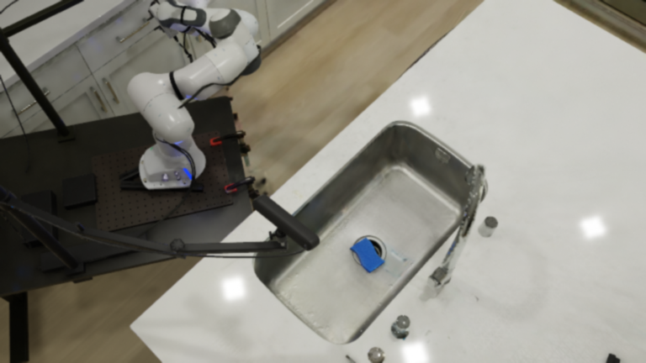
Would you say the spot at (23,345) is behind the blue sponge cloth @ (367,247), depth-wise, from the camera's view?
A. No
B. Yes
B. Yes
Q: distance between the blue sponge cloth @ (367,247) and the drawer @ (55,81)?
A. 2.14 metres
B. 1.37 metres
B. 1.37 metres
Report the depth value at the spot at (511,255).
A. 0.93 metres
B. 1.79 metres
B. 1.79 metres
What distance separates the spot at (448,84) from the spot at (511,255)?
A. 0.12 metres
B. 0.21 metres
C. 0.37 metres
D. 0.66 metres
D. 0.66 metres
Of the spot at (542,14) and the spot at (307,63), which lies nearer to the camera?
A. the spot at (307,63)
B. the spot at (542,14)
B. the spot at (542,14)
